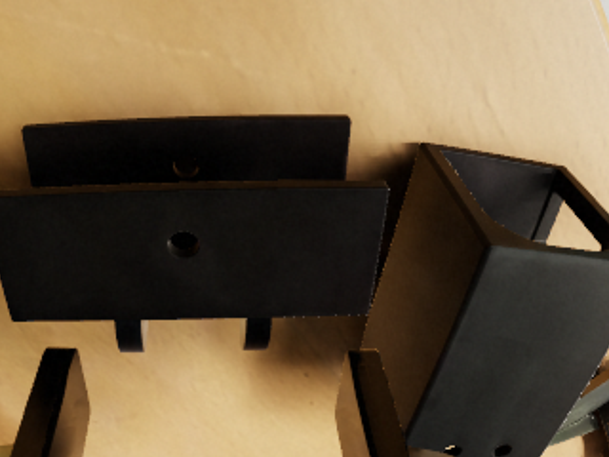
distance between pixel (499,322) and the black bracket at (278,252): 4.8 centimetres.
closer to viewer pixel (373,429) vs pixel (299,8): Pixel (373,429).
larger camera distance pixel (362,374) or pixel (577,223): Pixel (577,223).
